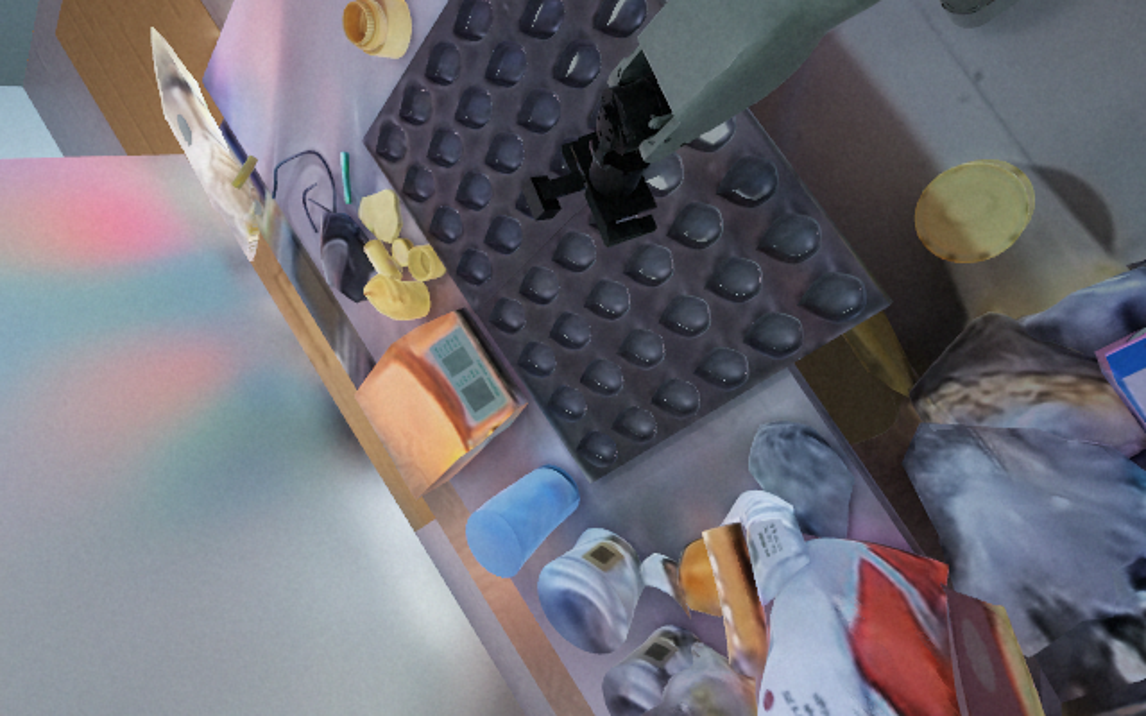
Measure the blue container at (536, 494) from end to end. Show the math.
True size ≈ 23.2 cm
Edges: (478, 562), (561, 468)
Apparent size = sqrt((561 - 478)^2 + (562 - 468)^2) = 125 px
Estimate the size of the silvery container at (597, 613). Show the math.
True size ≈ 20.1 cm
Edges: (557, 631), (635, 553)
Apparent size = sqrt((635 - 557)^2 + (631 - 553)^2) = 110 px
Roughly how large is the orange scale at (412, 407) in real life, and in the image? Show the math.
True size ≈ 27.3 cm
Edges: (398, 340), (474, 454)
Apparent size = sqrt((474 - 398)^2 + (454 - 340)^2) = 137 px
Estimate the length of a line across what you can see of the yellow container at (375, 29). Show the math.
True size ≈ 11.6 cm
Edges: (343, 29), (411, 29)
Apparent size = 411 - 343 = 68 px
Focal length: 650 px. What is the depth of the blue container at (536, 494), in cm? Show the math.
Depth = focal length * true size / apparent size = 650 * 23.2 / 125 = 120.6 cm
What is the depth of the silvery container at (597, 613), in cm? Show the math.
Depth = focal length * true size / apparent size = 650 * 20.1 / 110 = 118.8 cm
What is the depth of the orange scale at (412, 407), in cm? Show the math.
Depth = focal length * true size / apparent size = 650 * 27.3 / 137 = 129.5 cm
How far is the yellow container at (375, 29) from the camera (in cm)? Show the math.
Depth = focal length * true size / apparent size = 650 * 11.6 / 68 = 110.9 cm
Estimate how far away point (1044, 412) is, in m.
1.033
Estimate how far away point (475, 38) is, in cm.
109.0
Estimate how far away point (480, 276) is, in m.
1.234
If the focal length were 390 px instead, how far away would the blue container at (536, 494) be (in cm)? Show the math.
Depth = focal length * true size / apparent size = 390 * 23.2 / 125 = 72.4 cm
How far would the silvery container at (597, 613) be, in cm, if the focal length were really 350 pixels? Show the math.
Depth = focal length * true size / apparent size = 350 * 20.1 / 110 = 64.0 cm
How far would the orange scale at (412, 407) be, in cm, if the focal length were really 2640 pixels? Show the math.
Depth = focal length * true size / apparent size = 2640 * 27.3 / 137 = 526.1 cm
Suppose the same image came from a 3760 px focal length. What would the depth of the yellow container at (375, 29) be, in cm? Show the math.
Depth = focal length * true size / apparent size = 3760 * 11.6 / 68 = 641.4 cm
